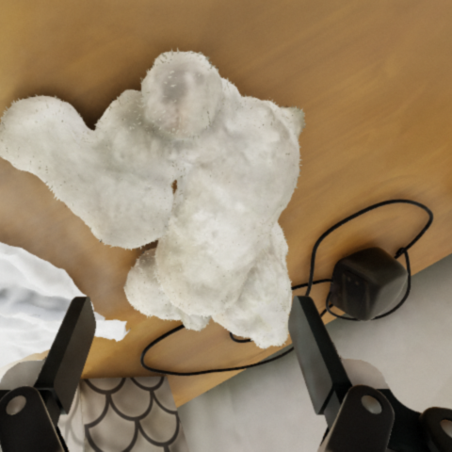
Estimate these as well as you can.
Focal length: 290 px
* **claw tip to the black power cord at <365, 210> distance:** 19.8 centimetres
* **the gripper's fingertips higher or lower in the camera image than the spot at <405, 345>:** higher
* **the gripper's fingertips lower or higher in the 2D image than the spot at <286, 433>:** higher
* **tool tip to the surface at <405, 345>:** 40.6 centimetres
